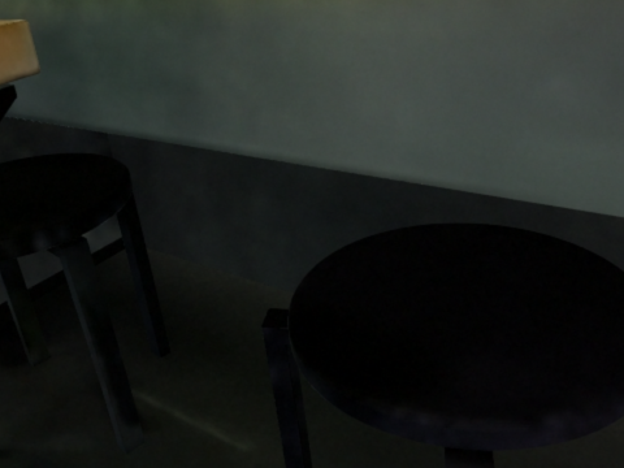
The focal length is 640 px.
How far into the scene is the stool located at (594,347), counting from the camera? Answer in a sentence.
I'd say 0.596 m.

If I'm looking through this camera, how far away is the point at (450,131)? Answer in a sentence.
It's roughly 0.369 m from the lens.

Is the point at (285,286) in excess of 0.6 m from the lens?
Yes

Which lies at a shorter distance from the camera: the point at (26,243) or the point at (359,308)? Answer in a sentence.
Pretty sure it's the point at (359,308).

